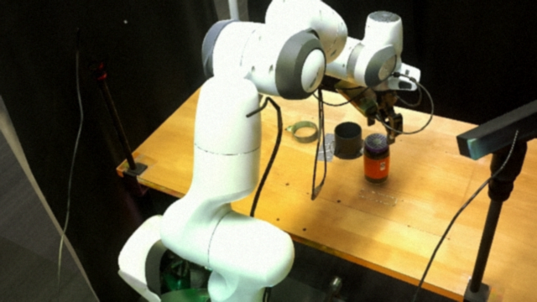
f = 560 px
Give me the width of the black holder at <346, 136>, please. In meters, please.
0.09 metres.
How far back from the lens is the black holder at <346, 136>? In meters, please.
1.70 metres.
